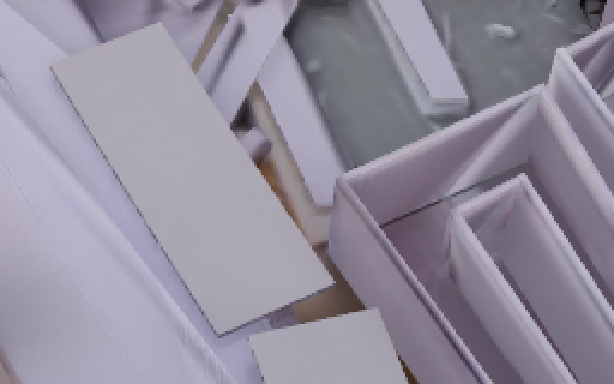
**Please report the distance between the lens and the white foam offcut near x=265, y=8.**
38.8 inches.

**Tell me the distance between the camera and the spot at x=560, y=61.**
36.0 inches.

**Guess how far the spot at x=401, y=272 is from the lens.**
33.9 inches.

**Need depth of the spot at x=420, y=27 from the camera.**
38.7 inches.

